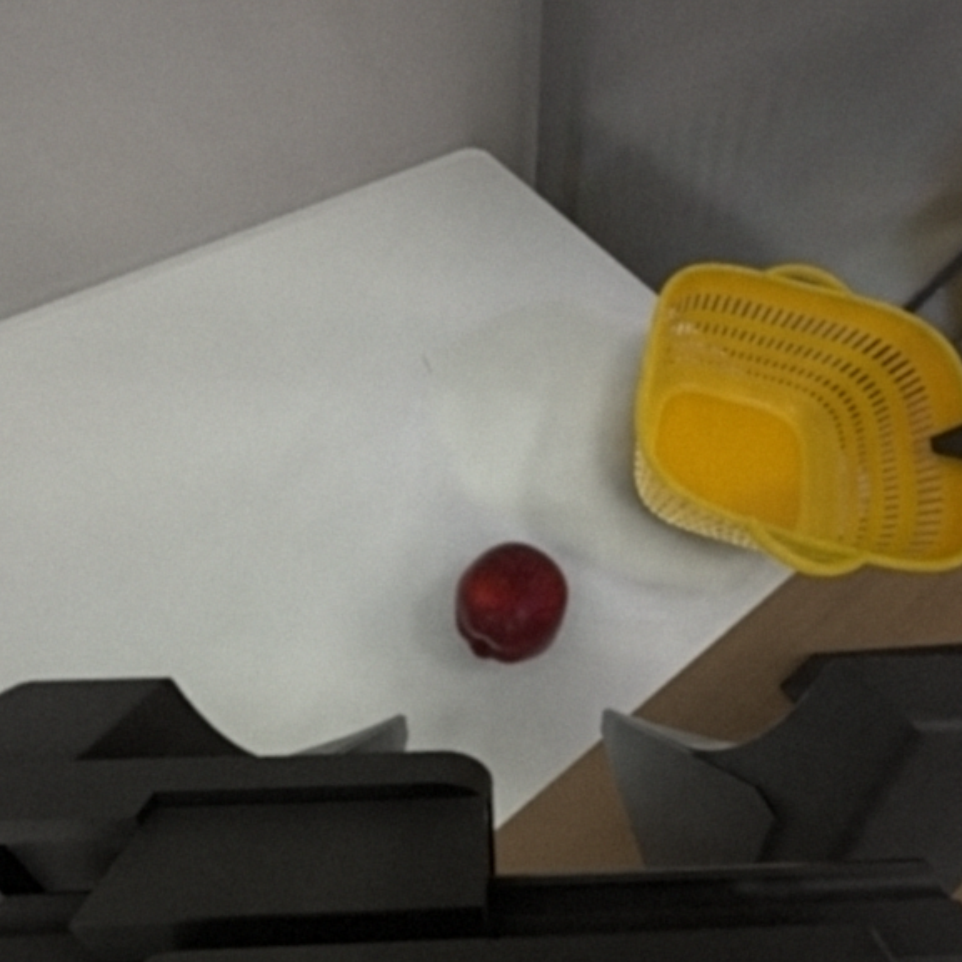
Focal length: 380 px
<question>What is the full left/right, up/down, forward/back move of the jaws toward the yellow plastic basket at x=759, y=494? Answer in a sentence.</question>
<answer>The three-part move needed to put the fingertips on the yellow plastic basket at x=759, y=494 is 199 mm right, 31 mm up and 167 mm forward.</answer>
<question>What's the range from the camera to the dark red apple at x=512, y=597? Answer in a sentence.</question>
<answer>The camera sees the dark red apple at x=512, y=597 at a depth of 204 mm.</answer>
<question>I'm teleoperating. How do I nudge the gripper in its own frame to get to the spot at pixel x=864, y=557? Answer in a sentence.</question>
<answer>In the gripper's own frame, the offset from the fingertips to the spot at pixel x=864, y=557 is 180 mm right, 37 mm up and 58 mm forward.</answer>
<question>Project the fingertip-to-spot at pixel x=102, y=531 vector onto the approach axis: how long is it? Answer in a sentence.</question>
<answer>The forward distance from the fingertips along the tool axis to the spot at pixel x=102, y=531 is 167 mm.</answer>
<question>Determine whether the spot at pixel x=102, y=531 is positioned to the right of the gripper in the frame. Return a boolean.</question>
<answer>False</answer>
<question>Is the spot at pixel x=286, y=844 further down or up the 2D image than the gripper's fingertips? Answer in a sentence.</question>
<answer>In the 2D image, the spot at pixel x=286, y=844 appears further down.</answer>
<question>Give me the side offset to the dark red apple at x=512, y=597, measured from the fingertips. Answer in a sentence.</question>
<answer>Laterally, the dark red apple at x=512, y=597 lies away from the gripper tips by 5 mm right.</answer>
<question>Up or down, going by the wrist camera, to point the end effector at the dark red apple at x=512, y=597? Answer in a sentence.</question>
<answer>Judging by the wrist camera, the tool tip reaches alignment with the dark red apple at x=512, y=597 by moving up.</answer>
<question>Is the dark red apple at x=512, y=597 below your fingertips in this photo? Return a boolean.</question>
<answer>False.</answer>
